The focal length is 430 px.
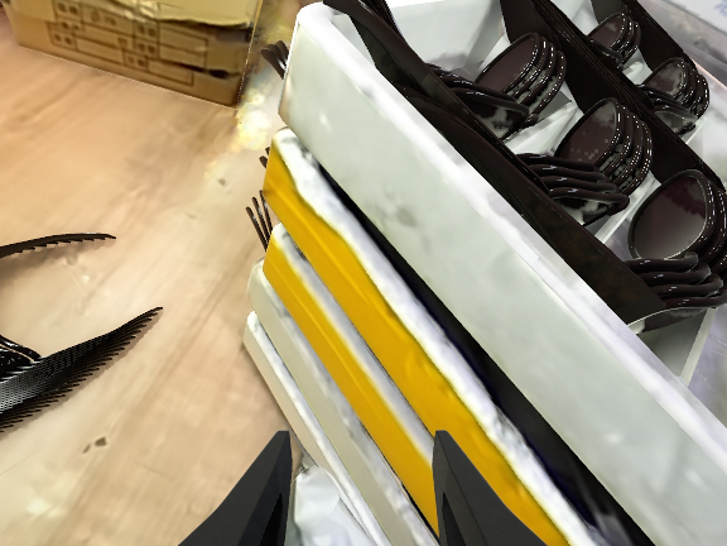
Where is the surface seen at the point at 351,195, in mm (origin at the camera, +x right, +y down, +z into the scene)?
(-6, -38, 210)

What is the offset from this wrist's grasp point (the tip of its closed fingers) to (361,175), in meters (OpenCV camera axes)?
(-0.001, -0.093, 0.081)

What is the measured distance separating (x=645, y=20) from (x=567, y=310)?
0.344 metres

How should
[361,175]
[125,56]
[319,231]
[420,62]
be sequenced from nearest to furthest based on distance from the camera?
[420,62]
[361,175]
[319,231]
[125,56]

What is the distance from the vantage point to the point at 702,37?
0.451 metres

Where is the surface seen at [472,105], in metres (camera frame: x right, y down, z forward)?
(0.051, -0.078, 0.200)

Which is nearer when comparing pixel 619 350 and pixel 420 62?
pixel 619 350

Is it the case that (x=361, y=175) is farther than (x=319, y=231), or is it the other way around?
(x=319, y=231)

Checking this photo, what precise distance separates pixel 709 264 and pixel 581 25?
0.295 m

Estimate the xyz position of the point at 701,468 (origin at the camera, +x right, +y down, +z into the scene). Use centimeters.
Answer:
(11.4, 6.6, 14.5)

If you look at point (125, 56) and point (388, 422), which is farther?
point (125, 56)

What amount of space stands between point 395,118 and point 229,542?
151 mm

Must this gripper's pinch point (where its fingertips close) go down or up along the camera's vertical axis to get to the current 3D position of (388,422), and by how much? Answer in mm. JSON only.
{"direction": "down", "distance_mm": 58}

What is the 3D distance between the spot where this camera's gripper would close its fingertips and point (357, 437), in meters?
0.264

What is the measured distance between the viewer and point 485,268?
172 mm

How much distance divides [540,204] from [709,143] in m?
0.325

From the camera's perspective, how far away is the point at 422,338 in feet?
0.752

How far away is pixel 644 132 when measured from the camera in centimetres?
24.2

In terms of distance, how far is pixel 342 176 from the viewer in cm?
20.8

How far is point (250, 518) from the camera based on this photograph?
0.079 metres

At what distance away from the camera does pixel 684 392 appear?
148 mm

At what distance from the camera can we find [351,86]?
0.587 feet

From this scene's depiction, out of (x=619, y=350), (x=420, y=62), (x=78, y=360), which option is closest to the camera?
(x=619, y=350)

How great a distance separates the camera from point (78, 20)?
606 mm

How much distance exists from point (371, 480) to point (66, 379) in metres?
0.316

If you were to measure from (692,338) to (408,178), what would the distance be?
0.491 feet

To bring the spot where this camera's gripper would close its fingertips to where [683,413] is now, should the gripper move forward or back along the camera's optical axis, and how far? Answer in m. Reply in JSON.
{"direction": "forward", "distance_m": 0.025}
